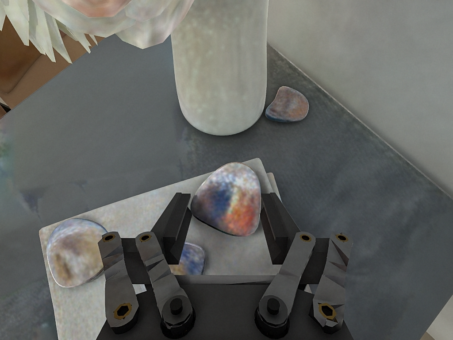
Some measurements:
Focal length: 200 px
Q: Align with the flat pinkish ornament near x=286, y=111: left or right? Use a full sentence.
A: Relative to the end effector, the flat pinkish ornament near x=286, y=111 falls on the right.
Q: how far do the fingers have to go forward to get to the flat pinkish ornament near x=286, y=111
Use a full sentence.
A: Along the gripper's pointing direction, the flat pinkish ornament near x=286, y=111 lies ahead of the fingertips by 15.0 centimetres.
